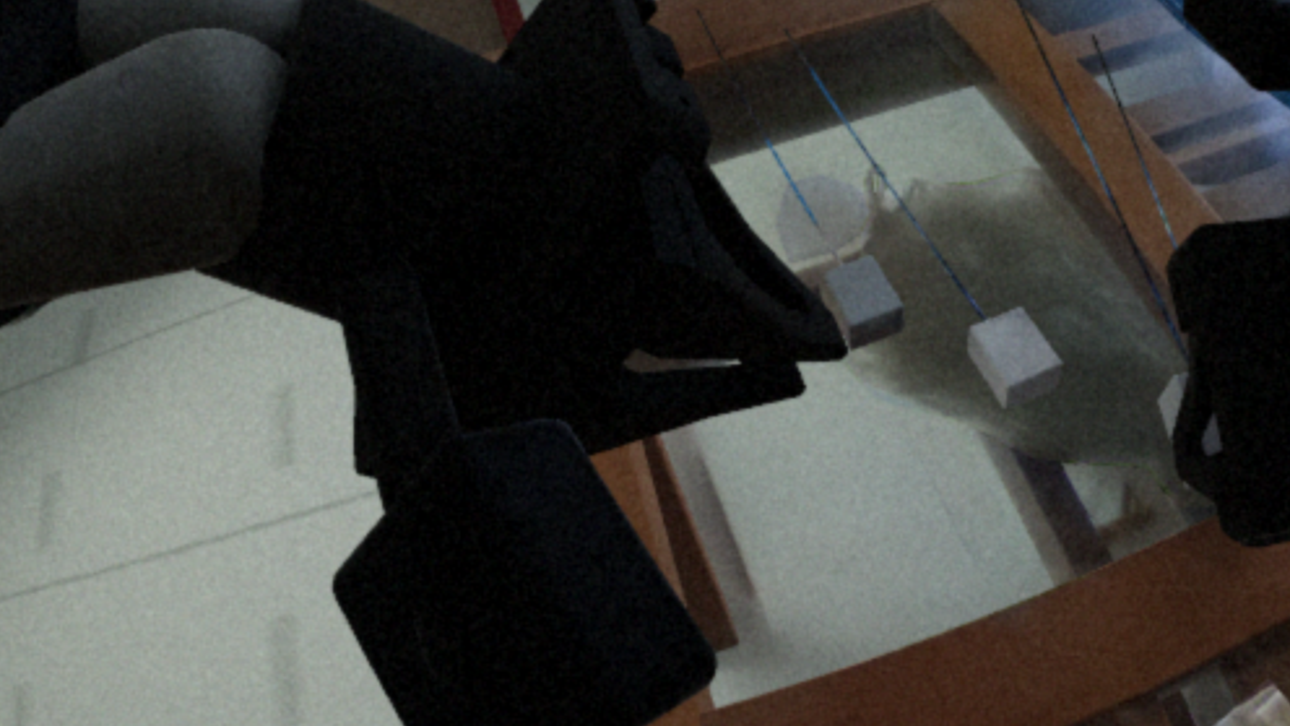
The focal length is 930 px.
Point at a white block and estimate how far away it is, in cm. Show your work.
Pixel: (1026, 370)
Opposite edges: (990, 320), (1039, 395)
Size in pixels = √((1039 − 990)² + (395 − 320)²) = 90 px
True size ≈ 3.5 cm
Distance from the camera = focal length × true size / size in pixels = 930 × 3.5 / 90 = 36.2 cm
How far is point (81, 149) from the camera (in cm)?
11.6
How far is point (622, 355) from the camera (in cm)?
16.7
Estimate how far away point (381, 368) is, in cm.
13.0
